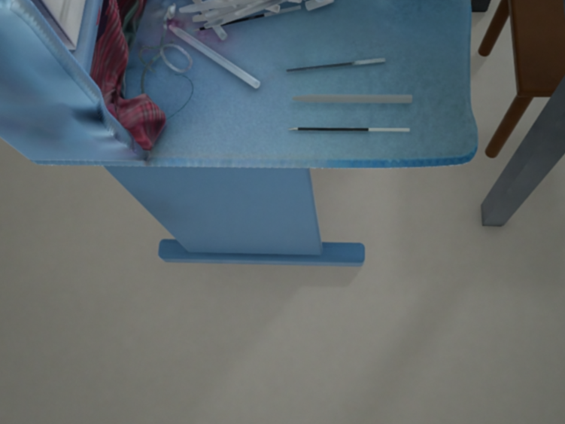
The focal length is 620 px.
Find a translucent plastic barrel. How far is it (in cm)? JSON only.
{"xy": [362, 99], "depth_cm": 66.3}
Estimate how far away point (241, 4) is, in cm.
69.8
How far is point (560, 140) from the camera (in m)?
0.83
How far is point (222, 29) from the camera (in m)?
0.69
